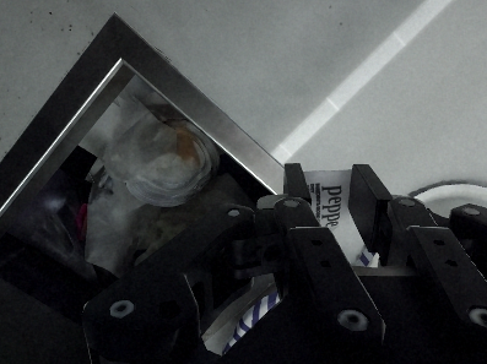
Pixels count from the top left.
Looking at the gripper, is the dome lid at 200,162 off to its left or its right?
left

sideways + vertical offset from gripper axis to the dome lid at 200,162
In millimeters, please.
88mm left, 83mm down

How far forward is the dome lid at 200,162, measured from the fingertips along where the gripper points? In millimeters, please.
approximately 251mm

